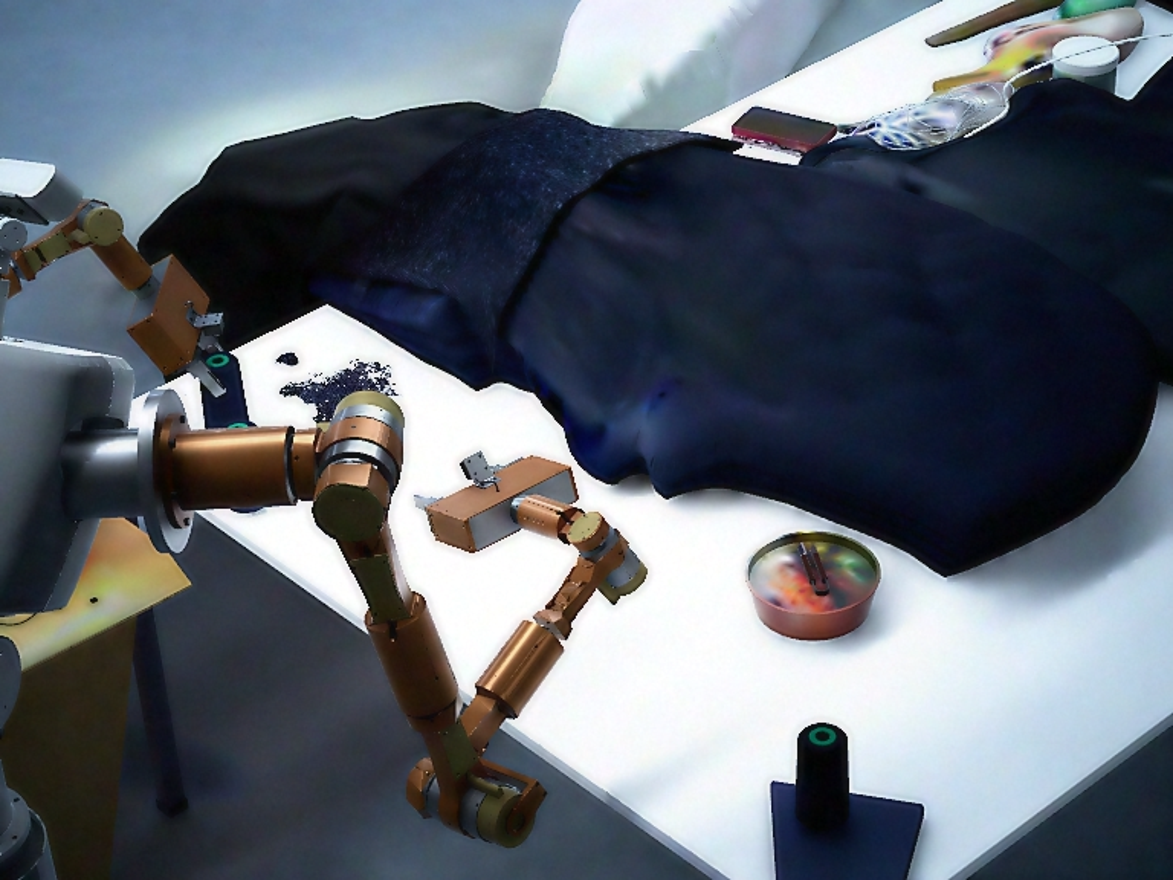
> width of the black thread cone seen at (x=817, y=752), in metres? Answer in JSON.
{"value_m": 0.06}
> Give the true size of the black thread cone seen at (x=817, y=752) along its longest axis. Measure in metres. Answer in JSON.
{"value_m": 0.12}
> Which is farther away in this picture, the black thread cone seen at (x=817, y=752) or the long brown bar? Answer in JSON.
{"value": "long brown bar"}
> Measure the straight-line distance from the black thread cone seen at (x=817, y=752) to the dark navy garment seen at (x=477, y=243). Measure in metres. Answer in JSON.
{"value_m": 1.04}
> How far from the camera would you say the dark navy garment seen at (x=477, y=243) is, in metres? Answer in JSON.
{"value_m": 3.72}
